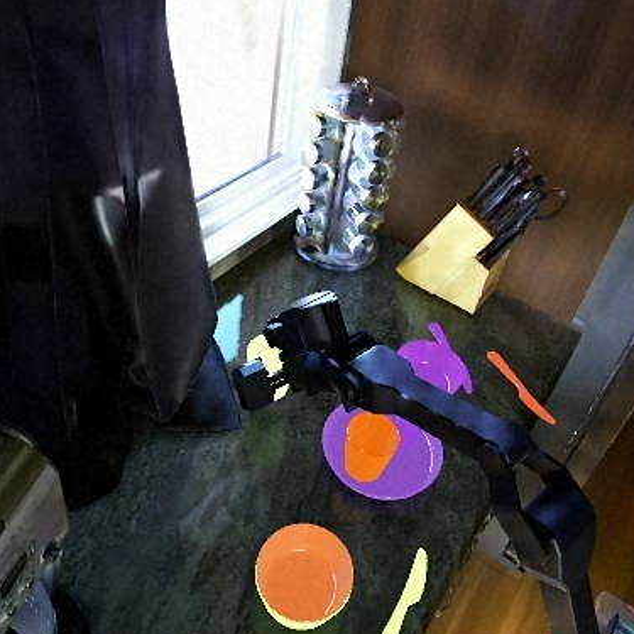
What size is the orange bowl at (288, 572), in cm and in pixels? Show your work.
Actual size ≈ 11.7 cm
Opposite edges: (257, 573), (352, 573)
Apparent size = 352 - 257 = 95 px
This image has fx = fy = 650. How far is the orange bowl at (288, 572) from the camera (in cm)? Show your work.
Depth = focal length * actual size / apparent size = 650 * 11.7 / 95 = 80.1 cm
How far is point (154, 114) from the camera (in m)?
0.784
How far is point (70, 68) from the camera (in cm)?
67.1
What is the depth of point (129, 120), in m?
0.784
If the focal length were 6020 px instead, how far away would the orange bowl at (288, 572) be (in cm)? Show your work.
Depth = focal length * actual size / apparent size = 6020 * 11.7 / 95 = 741.4 cm
